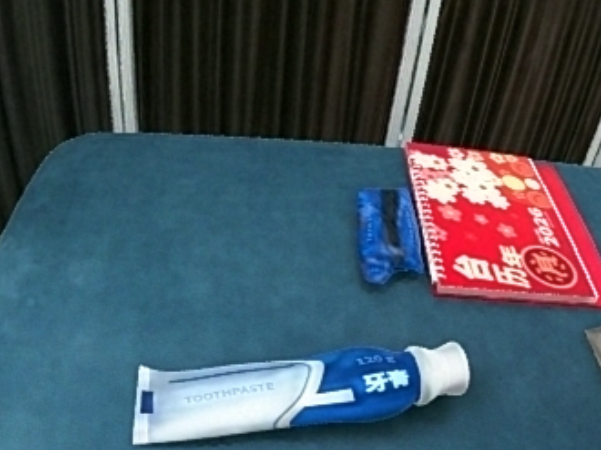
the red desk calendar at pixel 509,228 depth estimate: 467 mm.
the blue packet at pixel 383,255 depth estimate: 415 mm.
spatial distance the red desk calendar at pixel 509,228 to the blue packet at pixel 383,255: 132 mm.
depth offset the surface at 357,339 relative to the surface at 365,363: 60 mm.
